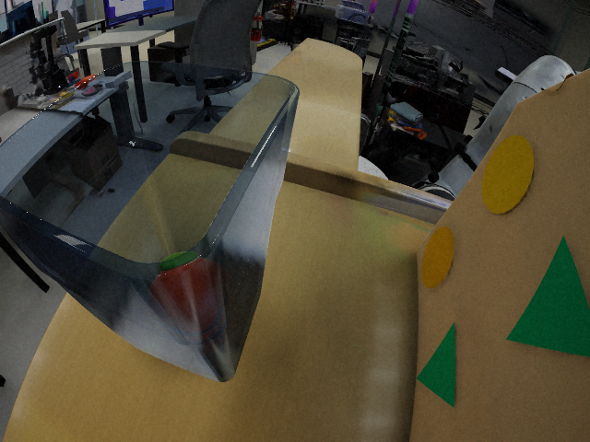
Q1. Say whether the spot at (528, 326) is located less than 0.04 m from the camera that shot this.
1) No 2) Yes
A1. 1

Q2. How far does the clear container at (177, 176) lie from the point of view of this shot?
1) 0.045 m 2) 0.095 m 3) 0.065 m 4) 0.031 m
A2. 2

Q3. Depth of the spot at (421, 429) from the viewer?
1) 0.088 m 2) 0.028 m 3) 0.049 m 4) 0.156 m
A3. 1

